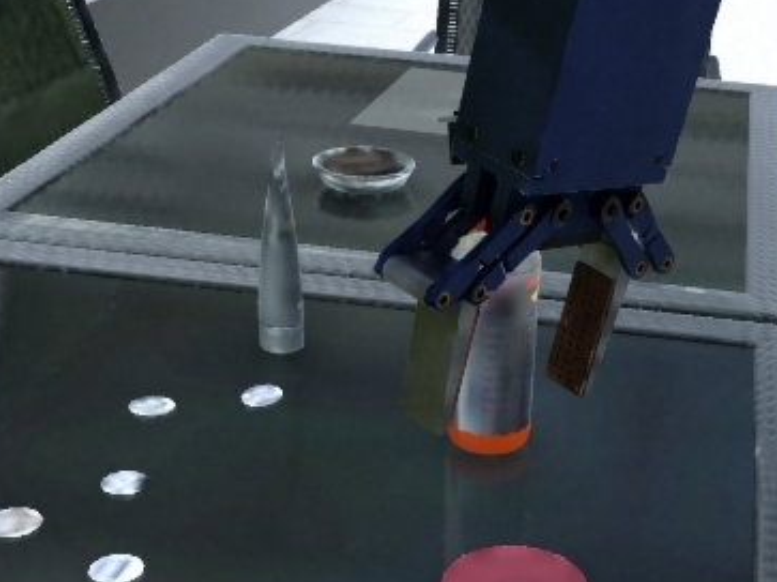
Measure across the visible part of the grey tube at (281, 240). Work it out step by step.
Real size: about 14.3 cm
Edge pixels: (281, 136), (281, 327)
Size in the image = 327 - 136 = 191 px
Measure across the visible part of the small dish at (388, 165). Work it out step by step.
Real size: about 9.8 cm
Edge pixels: (316, 170), (413, 170)
Size in the image = 413 - 316 = 97 px
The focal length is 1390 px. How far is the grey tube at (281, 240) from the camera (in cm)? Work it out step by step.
Depth = focal length * real size / size in the image = 1390 * 14.3 / 191 = 104.1 cm
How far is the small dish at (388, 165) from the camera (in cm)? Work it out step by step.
Depth = focal length * real size / size in the image = 1390 * 9.8 / 97 = 140.4 cm
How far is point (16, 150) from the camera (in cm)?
171.5
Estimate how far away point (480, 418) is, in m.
0.955
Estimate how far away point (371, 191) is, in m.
1.418
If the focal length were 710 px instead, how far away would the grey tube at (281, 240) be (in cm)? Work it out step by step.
Depth = focal length * real size / size in the image = 710 * 14.3 / 191 = 53.2 cm
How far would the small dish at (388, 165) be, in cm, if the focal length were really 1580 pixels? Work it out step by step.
Depth = focal length * real size / size in the image = 1580 * 9.8 / 97 = 159.6 cm
